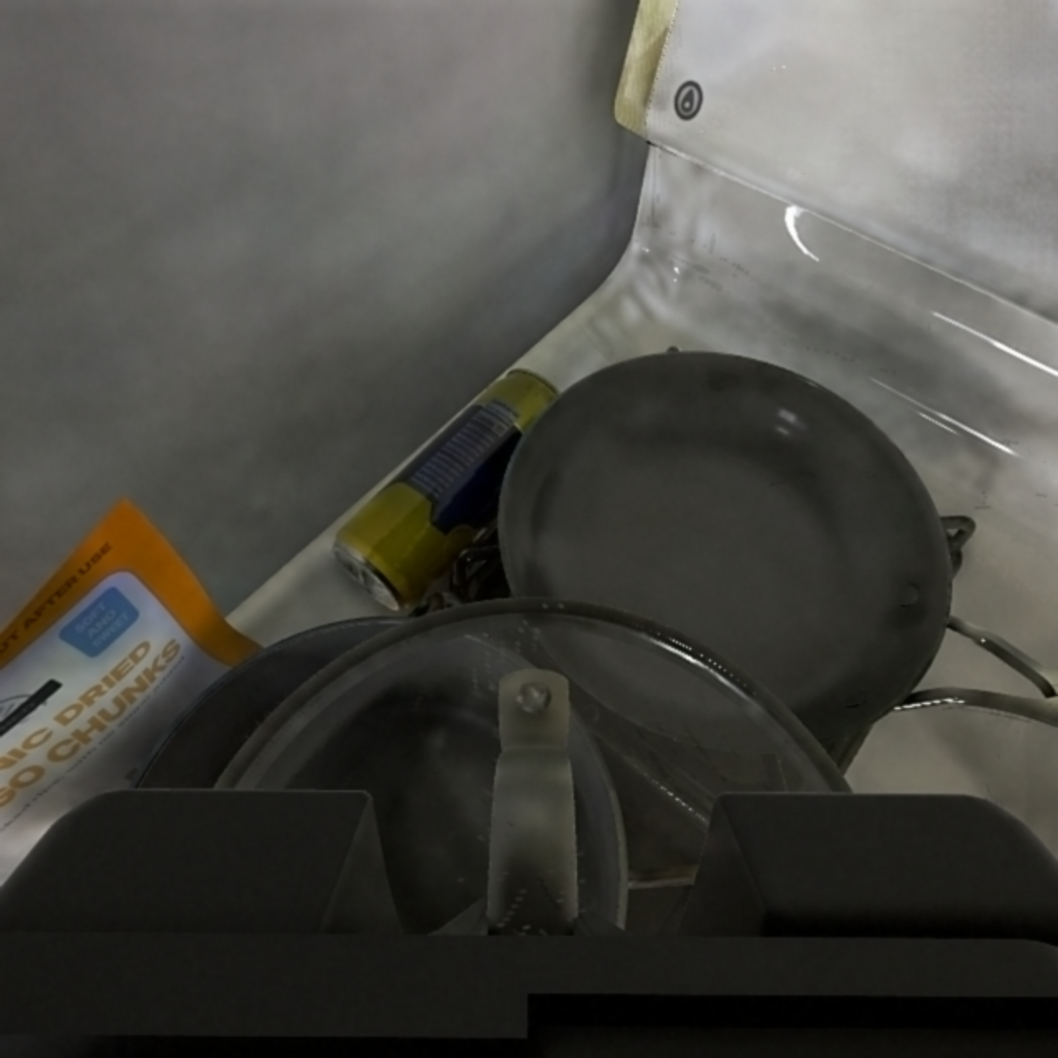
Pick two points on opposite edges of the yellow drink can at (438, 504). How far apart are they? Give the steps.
Physical size ≈ 15.8 cm
Opposite edges: (358, 585), (556, 387)
Size in the image = √((556 − 358)² + (585 − 387)²) = 280 px
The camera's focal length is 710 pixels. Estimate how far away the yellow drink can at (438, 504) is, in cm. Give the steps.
Distance from the camera = focal length × physical size / size in the image = 710 × 15.8 / 280 = 40.1 cm
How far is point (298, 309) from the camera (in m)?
0.346
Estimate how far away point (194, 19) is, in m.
0.237
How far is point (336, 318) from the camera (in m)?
0.369
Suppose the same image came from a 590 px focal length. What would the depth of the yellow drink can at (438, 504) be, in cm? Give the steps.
Distance from the camera = focal length × physical size / size in the image = 590 × 15.8 / 280 = 33.3 cm
